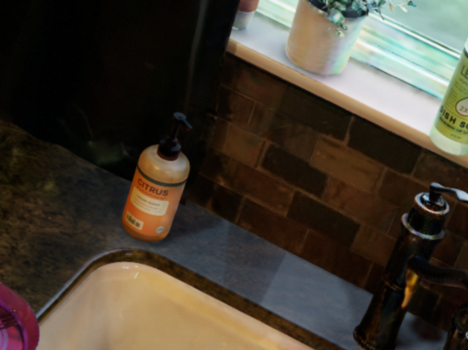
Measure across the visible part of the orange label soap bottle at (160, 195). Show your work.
Real size ≈ 6.7 cm
Edge pixels: (130, 186), (179, 202)
Apparent size = √((179 − 130)² + (202 − 186)²) = 52 px
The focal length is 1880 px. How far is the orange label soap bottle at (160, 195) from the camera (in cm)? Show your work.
Distance from the camera = focal length × real size ÷ apparent size = 1880 × 6.7 ÷ 52 = 242.2 cm
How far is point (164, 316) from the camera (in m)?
2.502
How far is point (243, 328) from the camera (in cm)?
246.7
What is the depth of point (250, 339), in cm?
246.6
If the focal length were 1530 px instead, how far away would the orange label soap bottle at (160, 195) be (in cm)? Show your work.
Distance from the camera = focal length × real size ÷ apparent size = 1530 × 6.7 ÷ 52 = 197.1 cm
